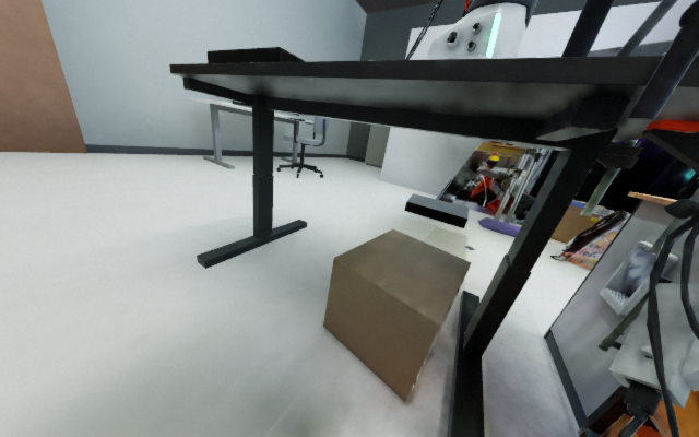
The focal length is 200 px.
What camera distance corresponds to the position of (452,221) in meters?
1.86

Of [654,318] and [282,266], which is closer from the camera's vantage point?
[654,318]

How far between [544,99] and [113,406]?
95.6 cm

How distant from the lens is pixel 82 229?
93.6 centimetres

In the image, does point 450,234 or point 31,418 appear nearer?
point 31,418

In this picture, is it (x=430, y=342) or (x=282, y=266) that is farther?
(x=282, y=266)

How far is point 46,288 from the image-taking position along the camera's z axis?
0.64 meters

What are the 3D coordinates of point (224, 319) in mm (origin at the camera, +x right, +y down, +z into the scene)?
(-392, 317, 639)

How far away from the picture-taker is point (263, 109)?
0.84 meters

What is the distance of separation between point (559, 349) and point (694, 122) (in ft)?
2.39

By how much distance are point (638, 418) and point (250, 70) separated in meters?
0.75

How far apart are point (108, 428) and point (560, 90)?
3.025 feet

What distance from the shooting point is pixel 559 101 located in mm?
286

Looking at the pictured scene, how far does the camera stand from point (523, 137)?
437 millimetres

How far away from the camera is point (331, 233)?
1.32 metres

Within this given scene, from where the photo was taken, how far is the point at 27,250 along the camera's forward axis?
0.77m

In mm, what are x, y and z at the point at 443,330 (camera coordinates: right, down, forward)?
(343, 406, 739)
